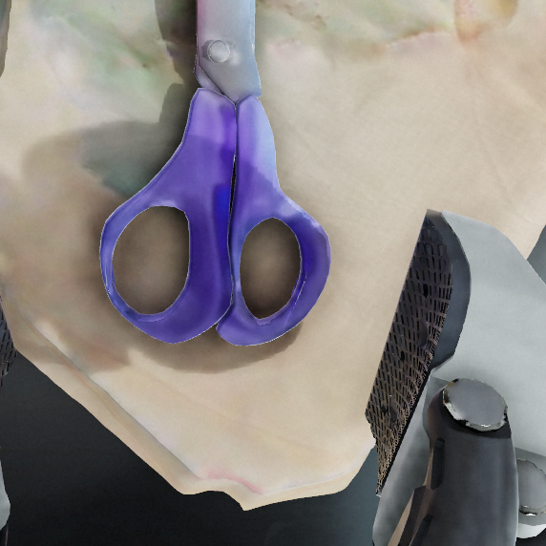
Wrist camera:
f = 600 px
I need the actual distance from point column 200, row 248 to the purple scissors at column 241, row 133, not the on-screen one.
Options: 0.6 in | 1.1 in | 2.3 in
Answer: 1.1 in
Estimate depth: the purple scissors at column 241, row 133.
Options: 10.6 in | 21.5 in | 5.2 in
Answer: 5.2 in
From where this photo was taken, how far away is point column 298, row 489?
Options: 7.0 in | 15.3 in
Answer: 7.0 in
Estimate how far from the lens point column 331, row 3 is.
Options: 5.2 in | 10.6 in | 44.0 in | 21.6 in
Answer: 5.2 in
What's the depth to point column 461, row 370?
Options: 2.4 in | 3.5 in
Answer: 3.5 in
